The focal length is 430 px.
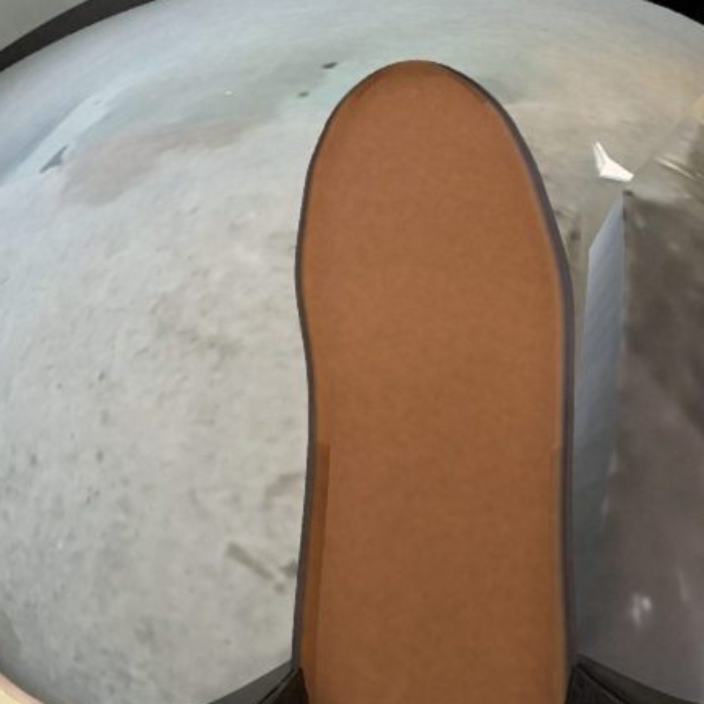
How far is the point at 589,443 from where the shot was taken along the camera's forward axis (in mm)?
172

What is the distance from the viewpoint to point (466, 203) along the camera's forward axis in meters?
0.129

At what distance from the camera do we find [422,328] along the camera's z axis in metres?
0.110

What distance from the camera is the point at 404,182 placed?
0.137 meters

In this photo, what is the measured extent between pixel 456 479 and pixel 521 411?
2.3 centimetres

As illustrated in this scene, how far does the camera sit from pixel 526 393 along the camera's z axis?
0.096 meters

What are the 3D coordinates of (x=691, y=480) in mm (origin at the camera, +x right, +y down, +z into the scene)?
(133, 49, 127)

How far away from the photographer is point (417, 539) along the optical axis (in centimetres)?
8.3

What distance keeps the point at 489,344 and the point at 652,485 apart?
0.320 ft

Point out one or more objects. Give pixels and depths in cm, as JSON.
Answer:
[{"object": "brown shoe sole", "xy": [429, 592], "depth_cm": 7.7}]

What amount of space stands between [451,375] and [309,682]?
3.03 inches

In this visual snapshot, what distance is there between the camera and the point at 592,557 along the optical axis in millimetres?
124

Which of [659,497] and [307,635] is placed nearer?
[307,635]

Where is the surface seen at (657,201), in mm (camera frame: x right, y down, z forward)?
(178, -97, 204)

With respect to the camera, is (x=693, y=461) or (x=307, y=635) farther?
(x=693, y=461)

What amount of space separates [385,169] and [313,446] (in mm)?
98

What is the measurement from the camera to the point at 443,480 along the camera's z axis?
0.089m

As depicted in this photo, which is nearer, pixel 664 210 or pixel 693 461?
pixel 693 461
